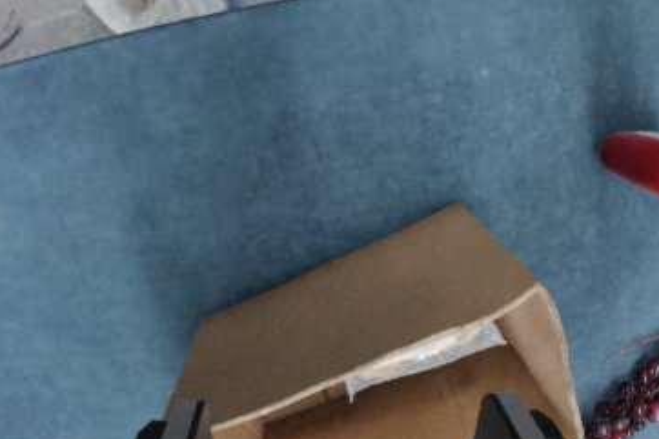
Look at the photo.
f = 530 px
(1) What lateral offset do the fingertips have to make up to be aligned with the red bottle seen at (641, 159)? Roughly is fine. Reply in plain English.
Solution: For the red bottle seen at (641, 159): 9 inches to the right.
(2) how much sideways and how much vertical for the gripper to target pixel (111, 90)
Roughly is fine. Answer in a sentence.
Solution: The offset is 6 inches to the left and 2 inches up.
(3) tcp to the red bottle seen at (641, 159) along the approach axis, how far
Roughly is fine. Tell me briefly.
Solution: About 9 inches.
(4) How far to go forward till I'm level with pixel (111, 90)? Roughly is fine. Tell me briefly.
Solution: 11 inches along the approach axis.
